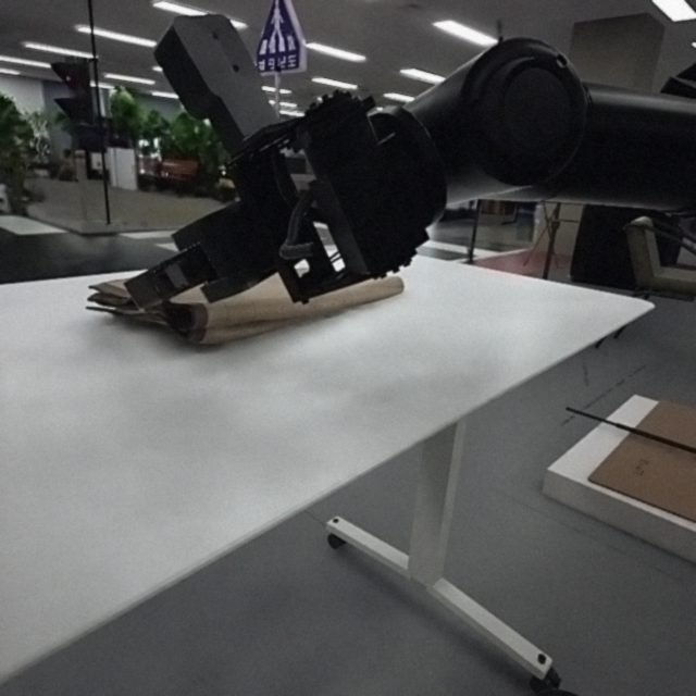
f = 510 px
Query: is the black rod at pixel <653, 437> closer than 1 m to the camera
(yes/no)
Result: No.
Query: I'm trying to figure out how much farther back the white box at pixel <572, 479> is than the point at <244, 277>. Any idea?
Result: 1.23 m.
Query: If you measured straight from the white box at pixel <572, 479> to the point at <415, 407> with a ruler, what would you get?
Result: 1.37 m.
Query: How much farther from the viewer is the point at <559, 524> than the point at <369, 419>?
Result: 1.13 m.
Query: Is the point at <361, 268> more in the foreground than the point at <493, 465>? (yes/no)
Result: Yes.
